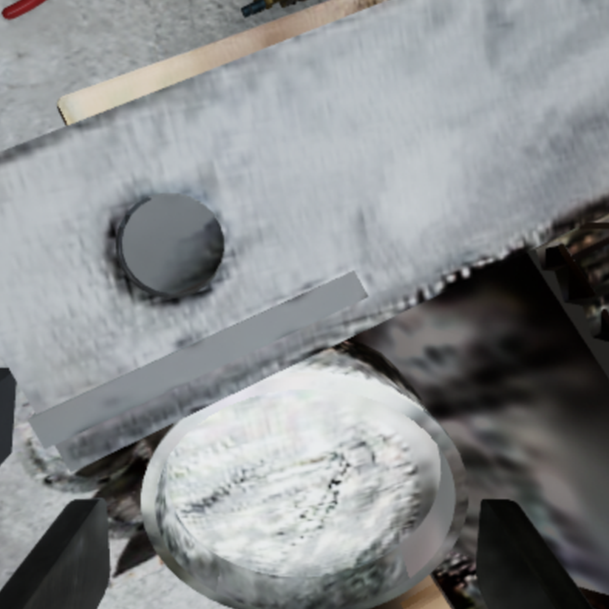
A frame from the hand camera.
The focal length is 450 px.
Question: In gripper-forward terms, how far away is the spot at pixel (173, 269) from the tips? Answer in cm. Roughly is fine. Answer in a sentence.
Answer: That'd be 3 centimetres.

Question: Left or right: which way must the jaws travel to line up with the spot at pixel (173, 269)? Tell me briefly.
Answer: Looks like left.

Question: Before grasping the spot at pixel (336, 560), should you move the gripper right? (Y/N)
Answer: Y

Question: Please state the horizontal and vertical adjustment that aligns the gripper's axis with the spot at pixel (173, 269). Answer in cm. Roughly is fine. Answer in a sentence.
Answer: Go 4 centimetres to the left and 6 centimetres up.

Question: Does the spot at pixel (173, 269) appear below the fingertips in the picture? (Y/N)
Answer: N.

